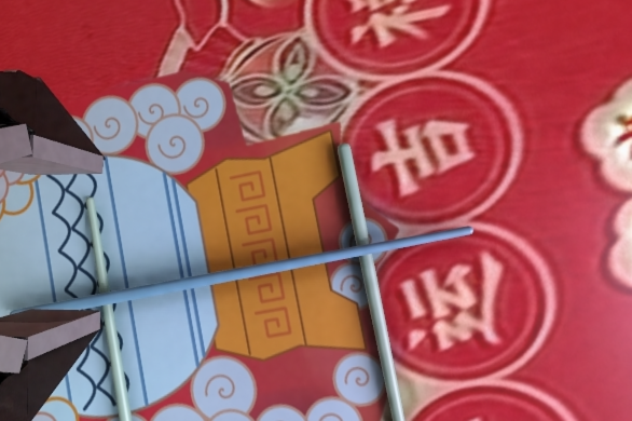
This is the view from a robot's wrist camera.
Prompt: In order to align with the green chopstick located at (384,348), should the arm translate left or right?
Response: right

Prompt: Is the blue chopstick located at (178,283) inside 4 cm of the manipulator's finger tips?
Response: no

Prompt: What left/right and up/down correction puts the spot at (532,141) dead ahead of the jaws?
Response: 18.5 cm right; 4.5 cm up

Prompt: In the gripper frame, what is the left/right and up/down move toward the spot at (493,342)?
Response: 16.6 cm right; 4.8 cm down

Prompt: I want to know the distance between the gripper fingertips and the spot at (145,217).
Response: 7.0 cm

